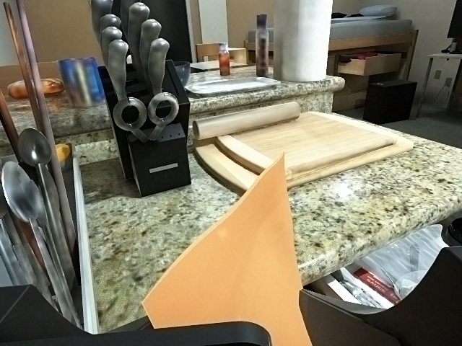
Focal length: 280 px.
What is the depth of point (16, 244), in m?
0.212
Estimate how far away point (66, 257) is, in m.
0.238
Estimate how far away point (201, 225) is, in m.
0.429
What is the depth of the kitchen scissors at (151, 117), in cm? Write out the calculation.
Real size ≈ 8.9 cm
Opposite edges: (115, 122), (176, 114)
Size in pixels = sqrt((176 - 115)^2 + (122 - 114)^2) = 62 px
Distance = focal length * real size / size in pixels = 280 * 8.9 / 62 = 40.2 cm
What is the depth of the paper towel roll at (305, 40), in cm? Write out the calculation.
Real size ≈ 15.8 cm
Opposite edges: (273, 40), (329, 41)
Size in pixels = sqrt((329 - 273)^2 + (41 - 40)^2) = 56 px
Distance = focal length * real size / size in pixels = 280 * 15.8 / 56 = 79.0 cm
